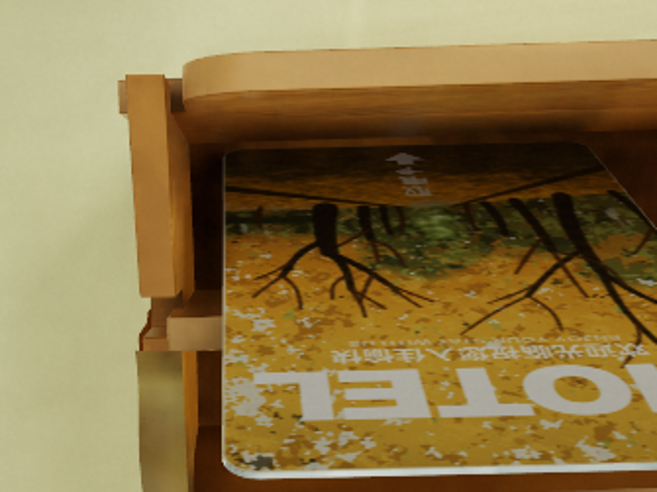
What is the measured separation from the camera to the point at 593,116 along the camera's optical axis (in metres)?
0.162

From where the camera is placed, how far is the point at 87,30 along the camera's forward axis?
0.253m

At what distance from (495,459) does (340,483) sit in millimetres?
53

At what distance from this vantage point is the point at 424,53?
0.121 meters

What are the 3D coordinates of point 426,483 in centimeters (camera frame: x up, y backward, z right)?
(-3.0, -15.9, 1.2)

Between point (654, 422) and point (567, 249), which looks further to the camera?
point (567, 249)

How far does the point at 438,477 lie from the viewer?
0.534 feet

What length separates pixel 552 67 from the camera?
122 millimetres

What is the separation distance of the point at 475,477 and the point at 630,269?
0.035 meters

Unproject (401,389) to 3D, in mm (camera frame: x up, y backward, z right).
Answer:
(-14, -121, 7)

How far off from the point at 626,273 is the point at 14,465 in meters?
0.153

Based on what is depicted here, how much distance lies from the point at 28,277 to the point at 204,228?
0.077 meters

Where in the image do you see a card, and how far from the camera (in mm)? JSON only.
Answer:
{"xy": [508, 263], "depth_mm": 148}

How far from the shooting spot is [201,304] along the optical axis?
6.25 inches

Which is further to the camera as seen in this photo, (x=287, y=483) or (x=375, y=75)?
(x=287, y=483)

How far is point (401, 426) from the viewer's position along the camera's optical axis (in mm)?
115

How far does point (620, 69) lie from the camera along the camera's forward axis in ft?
0.403
